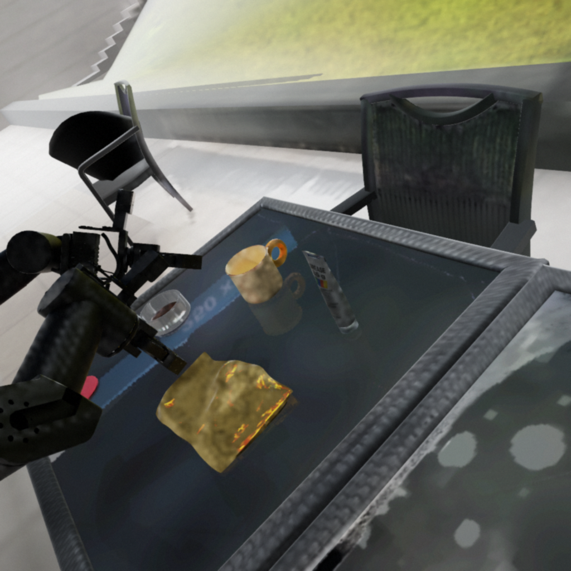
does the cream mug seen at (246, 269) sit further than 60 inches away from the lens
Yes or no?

No

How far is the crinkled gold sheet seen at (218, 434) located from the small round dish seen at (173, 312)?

roughly 14.8 inches

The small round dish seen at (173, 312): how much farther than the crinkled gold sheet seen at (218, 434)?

Looks like 12.0 inches.

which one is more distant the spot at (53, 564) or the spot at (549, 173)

That's the spot at (549, 173).

